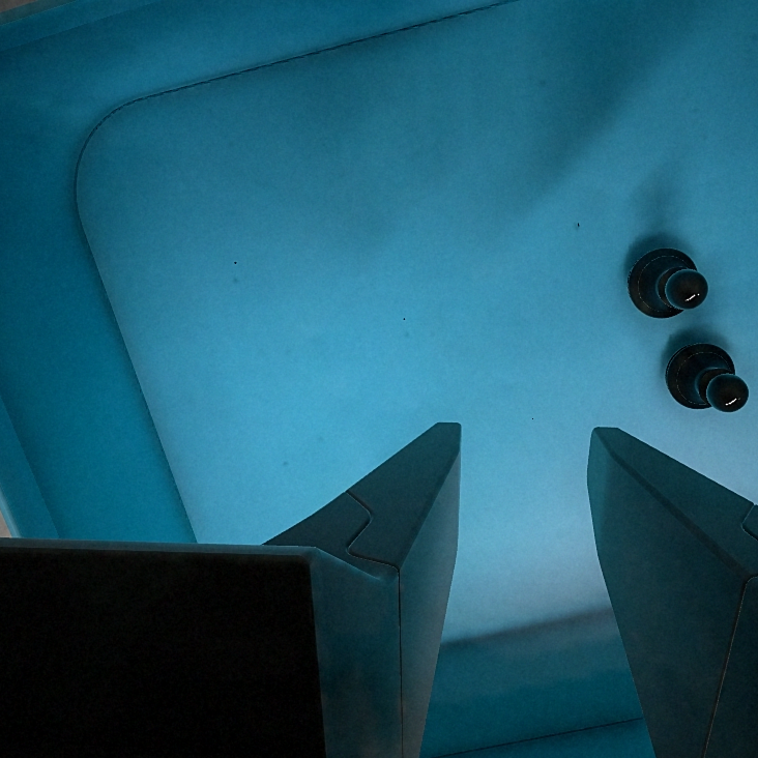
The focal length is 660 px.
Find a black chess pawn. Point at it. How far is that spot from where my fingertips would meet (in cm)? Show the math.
Where the fingertips would meet: at (524, 455), depth ≈ 11.1 cm
Black chess pawn: at (660, 297), depth ≈ 14.4 cm
Ahead = object depth - fingertip depth = 14.4 - 11.1 = 3.3 cm
Right of the fingertips ≈ 3.3 cm
Down from the fingertips ≈ -3.2 cm
Distance = √(ahead² + right² + down²) = √(3.3² + 3.3² + (-3.2)²) = 5.7 cm
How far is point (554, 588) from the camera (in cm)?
17.4
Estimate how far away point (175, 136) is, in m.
0.15
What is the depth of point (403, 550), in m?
0.06
